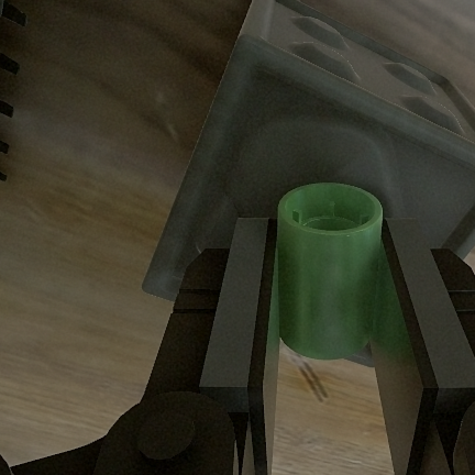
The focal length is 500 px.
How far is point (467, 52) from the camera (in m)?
0.125
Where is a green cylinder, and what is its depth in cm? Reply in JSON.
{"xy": [315, 239], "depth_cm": 7.0}
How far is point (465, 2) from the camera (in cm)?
11.9
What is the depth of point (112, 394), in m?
0.197
